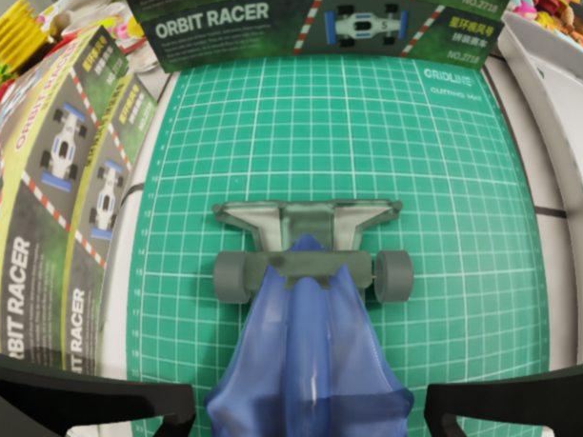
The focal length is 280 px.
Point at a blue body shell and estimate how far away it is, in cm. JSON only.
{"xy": [305, 389], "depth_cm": 7.6}
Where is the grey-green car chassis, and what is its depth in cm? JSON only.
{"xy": [271, 242], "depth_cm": 11.5}
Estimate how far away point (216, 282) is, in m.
0.096
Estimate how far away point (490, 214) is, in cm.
12.3
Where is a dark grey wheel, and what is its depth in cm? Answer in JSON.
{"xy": [390, 271], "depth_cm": 9.5}
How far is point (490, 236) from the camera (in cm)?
12.0
